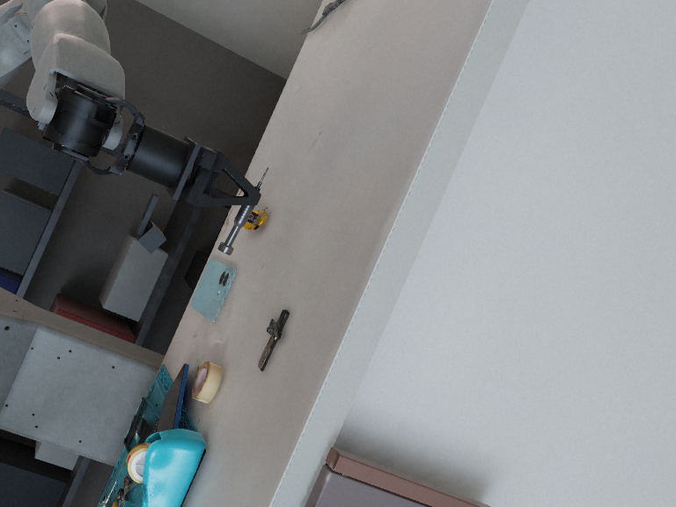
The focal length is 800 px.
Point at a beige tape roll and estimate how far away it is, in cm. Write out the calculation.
Pixel: (208, 378)
Endpoints: (200, 401), (213, 364)
Apparent span = sqrt((213 - 200)**2 + (401 - 364)**2) = 39 px
True span ~ 4.6 cm
Distance from the camera = focal length * true span / apparent span = 800 * 4.6 / 39 = 94.4 cm
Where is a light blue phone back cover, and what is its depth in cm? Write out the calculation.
Pixel: (211, 306)
Endpoints: (201, 314), (224, 263)
Apparent span = sqrt((224 - 201)**2 + (314 - 263)**2) = 56 px
True span ~ 8.0 cm
Distance from the camera = focal length * true span / apparent span = 800 * 8.0 / 56 = 114.3 cm
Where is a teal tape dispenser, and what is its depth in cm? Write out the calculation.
Pixel: (175, 463)
Endpoints: (144, 463), (191, 484)
Apparent span = sqrt((191 - 144)**2 + (484 - 463)**2) = 51 px
True span ~ 5.7 cm
Distance from the camera = focal length * true span / apparent span = 800 * 5.7 / 51 = 89.4 cm
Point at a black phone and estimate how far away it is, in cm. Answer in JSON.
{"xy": [172, 407], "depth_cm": 100.4}
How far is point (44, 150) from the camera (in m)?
2.61
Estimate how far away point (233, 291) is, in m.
1.04
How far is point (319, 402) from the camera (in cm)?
67.7
